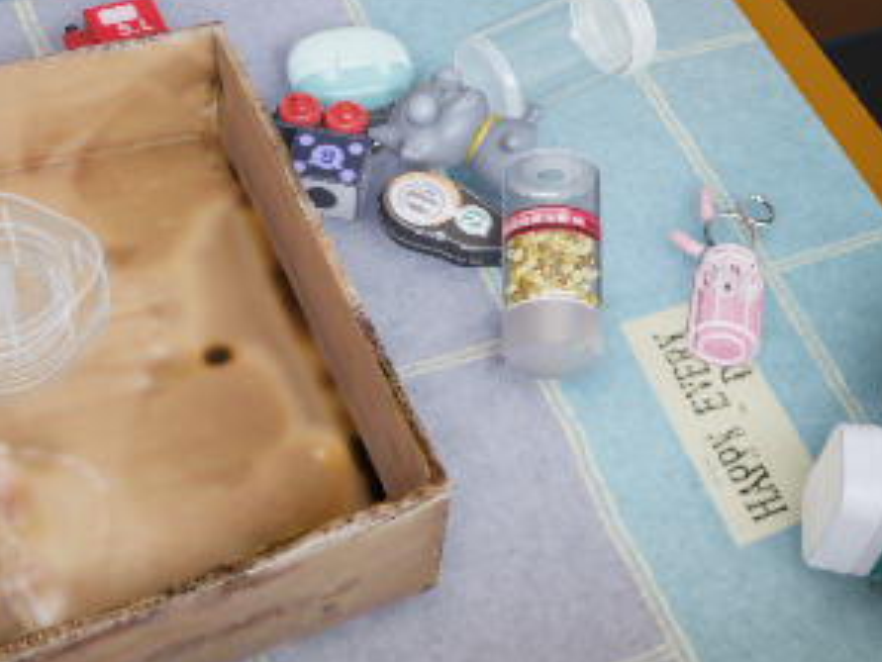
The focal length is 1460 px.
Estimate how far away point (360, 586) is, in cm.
52.1
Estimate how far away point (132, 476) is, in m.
0.549
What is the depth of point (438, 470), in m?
0.500
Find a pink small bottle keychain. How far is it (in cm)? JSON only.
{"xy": [732, 298], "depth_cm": 63.0}
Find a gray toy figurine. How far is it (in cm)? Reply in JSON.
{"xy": [429, 138], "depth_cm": 65.9}
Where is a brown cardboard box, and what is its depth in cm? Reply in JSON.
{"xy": [212, 417], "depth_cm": 57.3}
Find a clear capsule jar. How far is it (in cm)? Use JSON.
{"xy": [565, 206], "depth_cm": 61.8}
